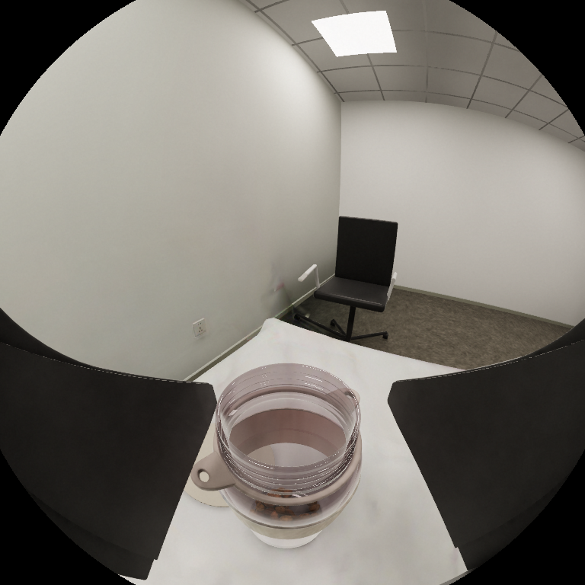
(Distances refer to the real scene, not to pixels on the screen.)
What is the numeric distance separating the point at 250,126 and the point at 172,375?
1.64 metres

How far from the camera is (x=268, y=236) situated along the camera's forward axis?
5.665ft

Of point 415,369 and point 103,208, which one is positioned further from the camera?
point 103,208

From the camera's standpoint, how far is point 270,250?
70.62 inches

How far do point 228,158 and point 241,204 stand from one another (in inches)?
12.33

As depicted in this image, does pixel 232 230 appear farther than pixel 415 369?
Yes

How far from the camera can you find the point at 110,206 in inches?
26.43

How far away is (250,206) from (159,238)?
2.330ft

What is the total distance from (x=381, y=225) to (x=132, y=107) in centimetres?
161.1

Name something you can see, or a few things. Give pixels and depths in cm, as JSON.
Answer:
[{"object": "office chair", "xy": [366, 273], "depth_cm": 162.9}, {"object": "clear bottle", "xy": [289, 452], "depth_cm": 15.6}]

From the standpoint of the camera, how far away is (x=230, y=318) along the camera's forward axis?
1.51m

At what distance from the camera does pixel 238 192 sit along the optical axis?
52.13 inches

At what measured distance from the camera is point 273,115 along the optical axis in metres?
1.40

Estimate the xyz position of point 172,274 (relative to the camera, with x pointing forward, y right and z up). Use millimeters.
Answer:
(1040, -603, 90)

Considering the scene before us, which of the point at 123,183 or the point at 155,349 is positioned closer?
the point at 123,183

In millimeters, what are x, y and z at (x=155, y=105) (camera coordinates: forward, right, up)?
(663, -627, 858)

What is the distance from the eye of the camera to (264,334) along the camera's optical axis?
50.8cm

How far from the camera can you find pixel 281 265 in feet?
6.53
